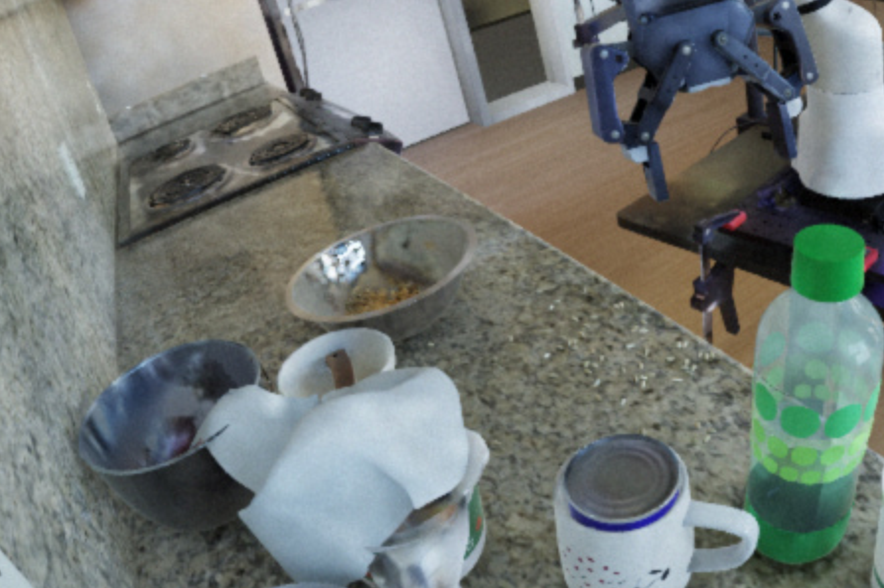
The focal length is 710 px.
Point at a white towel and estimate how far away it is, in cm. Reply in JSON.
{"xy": [328, 486], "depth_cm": 45.6}
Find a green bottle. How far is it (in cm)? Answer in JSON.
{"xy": [825, 383], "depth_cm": 34.6}
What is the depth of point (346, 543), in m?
0.467
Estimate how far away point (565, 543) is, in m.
0.436
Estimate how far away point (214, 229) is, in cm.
134.3
